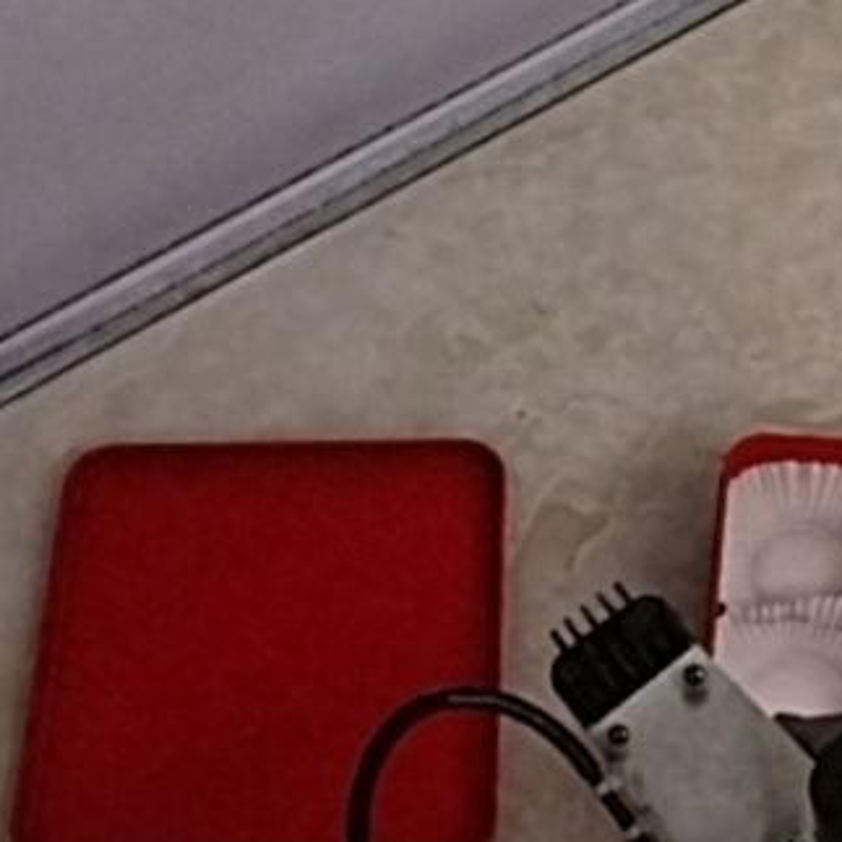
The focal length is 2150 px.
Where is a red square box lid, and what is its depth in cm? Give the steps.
Pixel: (230, 639)
Endpoints: (37, 659), (503, 659)
Span in pixels = 503 − 37 = 466 px
Real span ≈ 18.9 cm
Distance from the camera = focal length × real span ÷ span in pixels = 2150 × 18.9 ÷ 466 = 87.2 cm
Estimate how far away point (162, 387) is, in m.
0.940
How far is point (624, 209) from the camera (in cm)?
98.5
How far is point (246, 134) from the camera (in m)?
0.989
